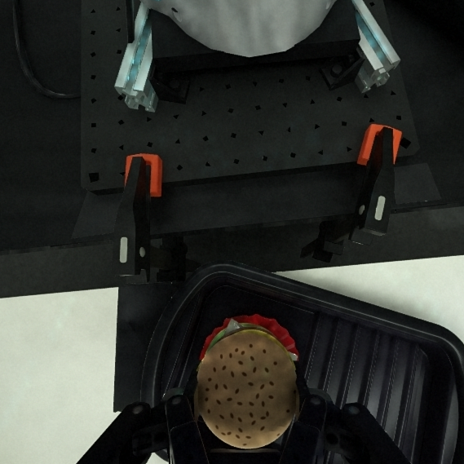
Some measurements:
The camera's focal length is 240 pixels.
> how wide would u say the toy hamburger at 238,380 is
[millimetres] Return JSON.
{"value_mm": 60}
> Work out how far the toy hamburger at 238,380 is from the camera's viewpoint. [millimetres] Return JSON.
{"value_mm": 136}
